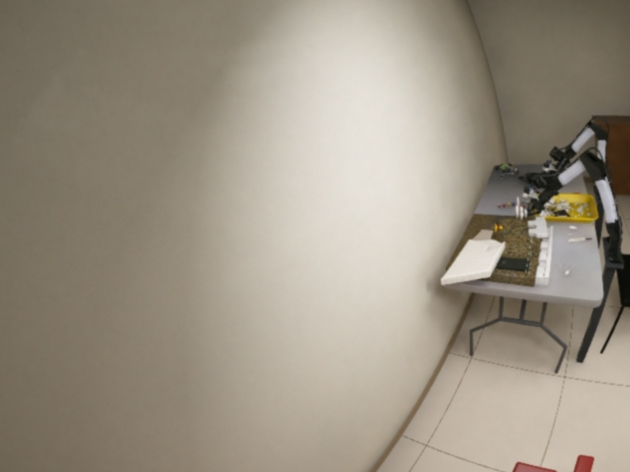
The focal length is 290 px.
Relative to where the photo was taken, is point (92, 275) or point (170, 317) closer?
point (92, 275)

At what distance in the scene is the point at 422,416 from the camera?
1412 mm

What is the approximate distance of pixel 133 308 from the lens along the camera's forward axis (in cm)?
46.9

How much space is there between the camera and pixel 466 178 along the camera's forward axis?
69.32 inches

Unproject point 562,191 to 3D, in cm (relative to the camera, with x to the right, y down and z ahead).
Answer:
(159.5, -29.1, 140.9)

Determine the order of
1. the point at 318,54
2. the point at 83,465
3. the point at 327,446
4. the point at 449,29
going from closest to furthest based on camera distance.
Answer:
1. the point at 83,465
2. the point at 318,54
3. the point at 327,446
4. the point at 449,29

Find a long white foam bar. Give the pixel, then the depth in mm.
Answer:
[545, 261], 1002 mm

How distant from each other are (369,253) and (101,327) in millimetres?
811

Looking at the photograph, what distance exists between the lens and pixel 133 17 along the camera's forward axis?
1.314 ft

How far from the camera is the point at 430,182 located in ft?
4.33

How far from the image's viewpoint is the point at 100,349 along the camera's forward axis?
416mm

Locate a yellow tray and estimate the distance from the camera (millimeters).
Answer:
(574, 197), 1254 millimeters

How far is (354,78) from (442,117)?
813mm

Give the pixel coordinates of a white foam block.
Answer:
(467, 268)

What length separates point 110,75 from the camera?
398mm

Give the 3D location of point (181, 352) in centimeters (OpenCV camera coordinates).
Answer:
(-27.8, 24.3, 53.8)

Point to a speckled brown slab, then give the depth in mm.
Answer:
(520, 246), 1134 mm

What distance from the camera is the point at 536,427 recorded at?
101.0cm

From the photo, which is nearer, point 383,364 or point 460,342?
point 383,364

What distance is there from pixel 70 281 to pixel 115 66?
0.41 metres

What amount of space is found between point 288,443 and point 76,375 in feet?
2.16
